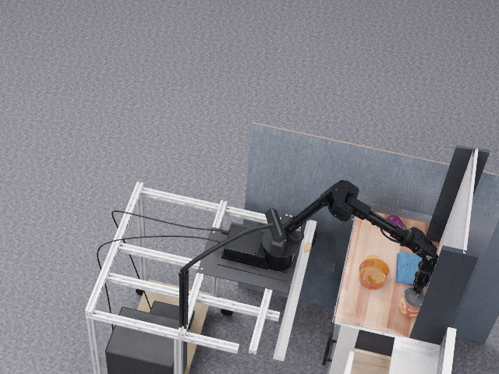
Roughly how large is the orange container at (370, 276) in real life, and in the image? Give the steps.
Real size: about 9.2 cm
Edge pixels: (364, 286), (382, 260)
Size in the image = sqrt((382 - 364)^2 + (286 - 260)^2) = 32 px
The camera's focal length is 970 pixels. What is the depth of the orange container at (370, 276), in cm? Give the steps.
Distance from the camera = focal length * real size / size in the image = 970 * 9.2 / 32 = 278.9 cm
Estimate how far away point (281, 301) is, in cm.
334.0
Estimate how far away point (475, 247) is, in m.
2.90
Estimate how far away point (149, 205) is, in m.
3.57
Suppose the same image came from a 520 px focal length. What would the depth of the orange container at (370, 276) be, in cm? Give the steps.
Distance from the camera = focal length * real size / size in the image = 520 * 9.2 / 32 = 149.5 cm
